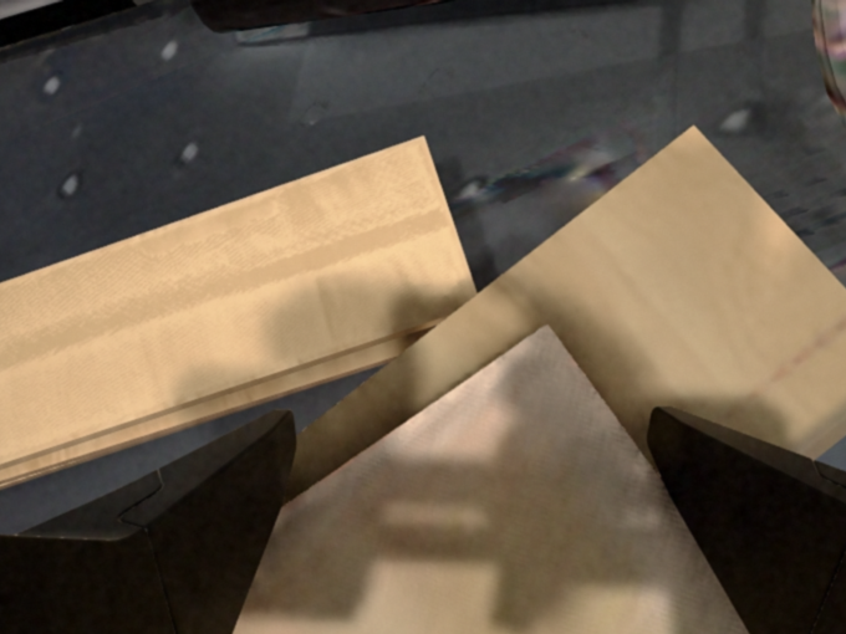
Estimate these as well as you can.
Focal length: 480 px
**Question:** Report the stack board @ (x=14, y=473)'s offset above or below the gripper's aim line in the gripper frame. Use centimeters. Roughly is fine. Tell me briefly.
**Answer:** Should be 9 cm down.

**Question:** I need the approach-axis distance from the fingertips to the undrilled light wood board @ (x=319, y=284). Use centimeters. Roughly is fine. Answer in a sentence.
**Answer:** It's 13 cm.

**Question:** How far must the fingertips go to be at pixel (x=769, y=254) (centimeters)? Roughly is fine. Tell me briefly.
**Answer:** 9 cm from the fingertips.

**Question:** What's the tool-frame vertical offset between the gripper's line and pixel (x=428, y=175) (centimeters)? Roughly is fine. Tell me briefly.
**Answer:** Roughly 5 cm up.

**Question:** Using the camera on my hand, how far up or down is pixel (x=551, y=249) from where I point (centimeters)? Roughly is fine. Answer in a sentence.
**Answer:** Jog 4 cm up.

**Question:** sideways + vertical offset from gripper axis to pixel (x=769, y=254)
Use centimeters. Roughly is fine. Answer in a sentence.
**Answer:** It's 8 cm right and 4 cm up.

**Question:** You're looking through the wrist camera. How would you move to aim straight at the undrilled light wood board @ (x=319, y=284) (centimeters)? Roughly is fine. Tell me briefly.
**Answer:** 6 cm left and 1 cm up.

